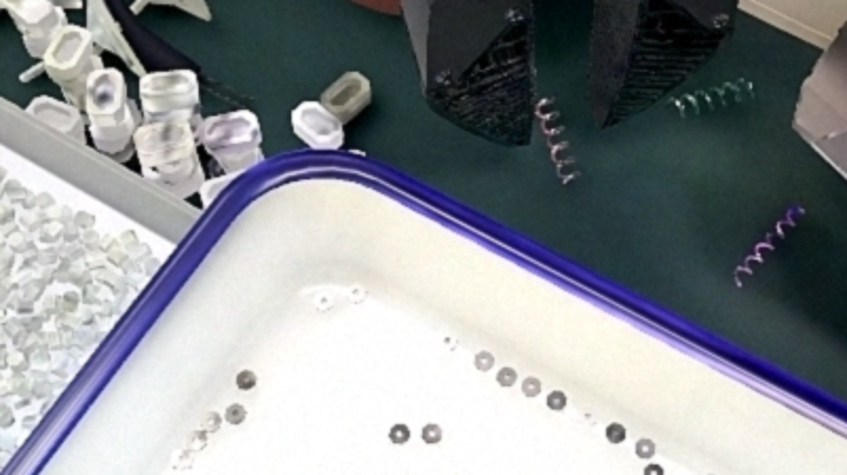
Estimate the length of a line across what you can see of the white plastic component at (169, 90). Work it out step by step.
Actual size ≈ 1.5 cm
Edges: (139, 94), (198, 87)
Size in pixels = √((198 - 139)² + (94 - 87)²) = 59 px
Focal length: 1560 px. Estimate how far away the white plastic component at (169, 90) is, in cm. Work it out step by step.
Depth = focal length · actual size / size in pixels = 1560 · 1.5 / 59 = 39.7 cm
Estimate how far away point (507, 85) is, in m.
0.370
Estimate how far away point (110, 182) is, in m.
0.396
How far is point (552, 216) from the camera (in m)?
0.414
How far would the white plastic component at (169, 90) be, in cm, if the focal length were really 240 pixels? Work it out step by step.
Depth = focal length · actual size / size in pixels = 240 · 1.5 / 59 = 6.1 cm
